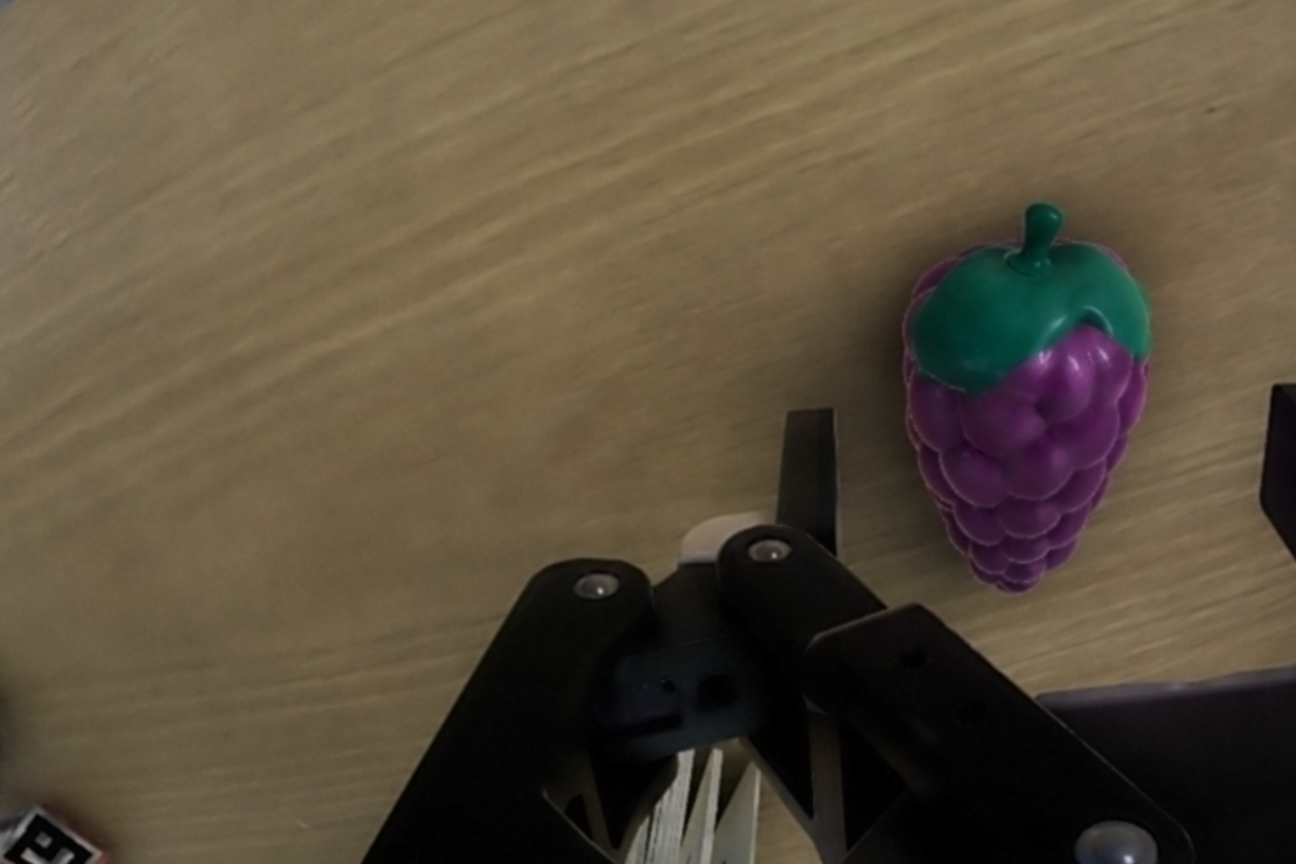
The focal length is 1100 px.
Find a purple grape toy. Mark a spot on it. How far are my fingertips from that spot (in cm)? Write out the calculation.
Where the fingertips would meet: pixel (1050, 435), depth ≈ 16.8 cm
Purple grape toy: pixel (1024, 487), depth ≈ 18.0 cm
Ahead = object depth - fingertip depth = 18.0 - 16.8 = 1.2 cm
Right of the fingertips ≈ -0.2 cm
Down from the fingertips ≈ 1.0 cm
Straight-line distance = √(ahead² + right² + down²) = √(1.2² + (-0.2)² + 1.0²) = 1.6 cm
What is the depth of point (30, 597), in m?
0.247
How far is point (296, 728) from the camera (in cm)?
25.7
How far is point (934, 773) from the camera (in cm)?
7.9
